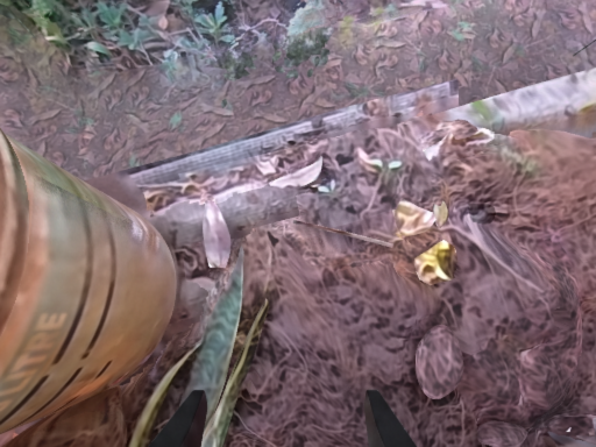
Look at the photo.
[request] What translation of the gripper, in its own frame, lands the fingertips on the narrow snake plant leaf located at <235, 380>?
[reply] left: 4.4 cm, then down: 10.9 cm, then forward: 9.3 cm
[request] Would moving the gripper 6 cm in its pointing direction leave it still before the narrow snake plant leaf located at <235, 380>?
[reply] yes
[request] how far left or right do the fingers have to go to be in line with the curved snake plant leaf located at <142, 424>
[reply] left: 11.3 cm
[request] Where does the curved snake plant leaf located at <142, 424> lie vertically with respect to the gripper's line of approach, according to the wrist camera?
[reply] down: 13.6 cm
